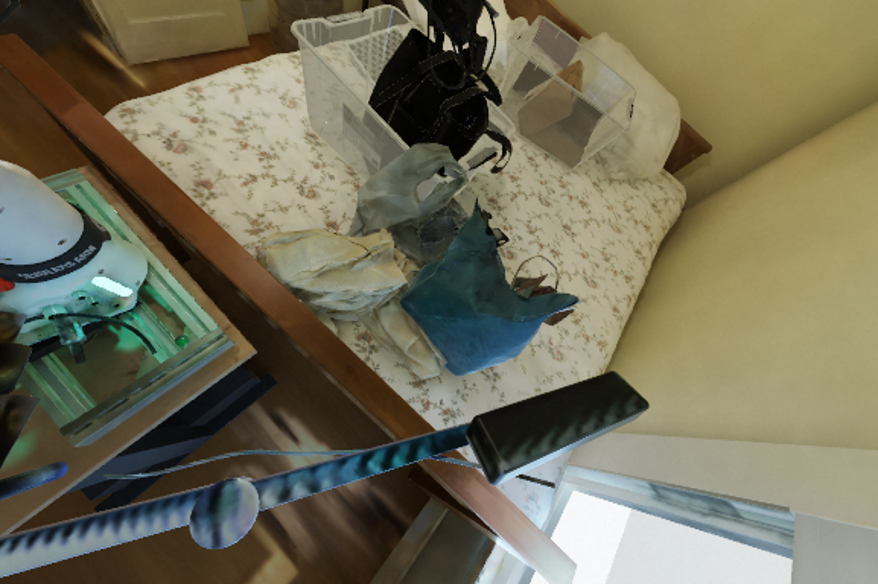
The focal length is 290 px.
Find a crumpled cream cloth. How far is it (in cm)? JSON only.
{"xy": [318, 265], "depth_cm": 60.9}
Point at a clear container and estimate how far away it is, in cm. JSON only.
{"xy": [554, 126], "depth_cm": 119.6}
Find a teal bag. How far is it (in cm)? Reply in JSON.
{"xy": [467, 300], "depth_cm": 56.1}
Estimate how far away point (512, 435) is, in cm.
20.3
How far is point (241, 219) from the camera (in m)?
0.743
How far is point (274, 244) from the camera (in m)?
0.640
